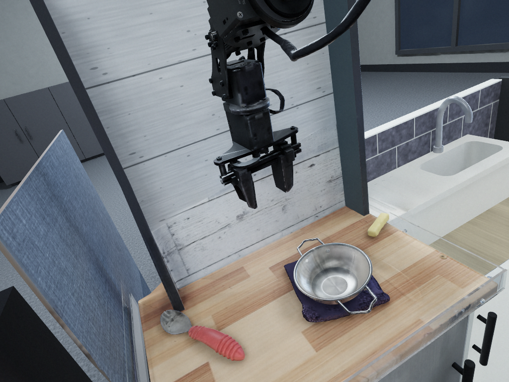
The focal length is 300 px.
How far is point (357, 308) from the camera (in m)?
0.356
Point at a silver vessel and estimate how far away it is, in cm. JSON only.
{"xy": [324, 270], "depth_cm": 41.5}
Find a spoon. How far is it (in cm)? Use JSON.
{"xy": [214, 341], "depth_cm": 35.1}
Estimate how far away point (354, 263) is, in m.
0.401
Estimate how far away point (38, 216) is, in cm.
29.5
